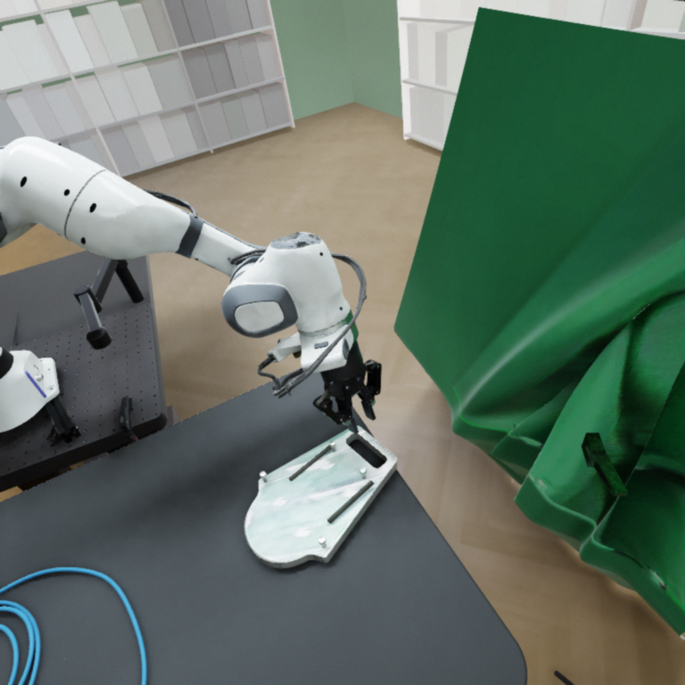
| distance from camera to the flat plate at (305,500) | 753 millimetres |
| viewer distance to the blue cable at (139,638) | 647 millimetres |
| camera-to-spot at (267,660) distance | 610 millimetres |
